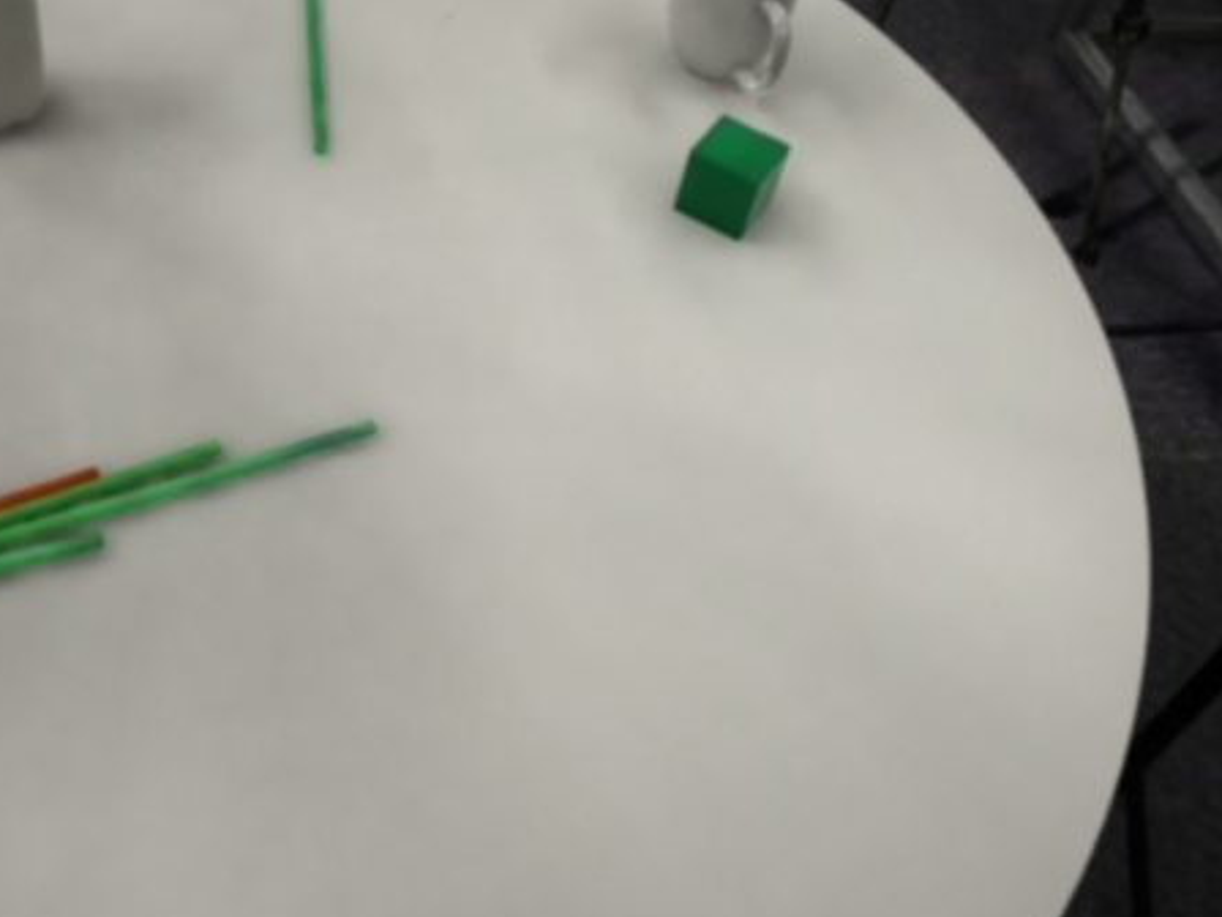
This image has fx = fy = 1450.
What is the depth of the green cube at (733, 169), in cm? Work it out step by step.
True size ≈ 6.9 cm
Opposite edges: (705, 226), (754, 128)
Size in the image = √((754 − 705)² + (226 − 128)²) = 110 px
Distance from the camera = focal length × true size / size in the image = 1450 × 6.9 / 110 = 91.0 cm
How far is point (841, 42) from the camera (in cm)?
109.9
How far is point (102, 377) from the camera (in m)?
0.78
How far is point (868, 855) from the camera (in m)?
0.65
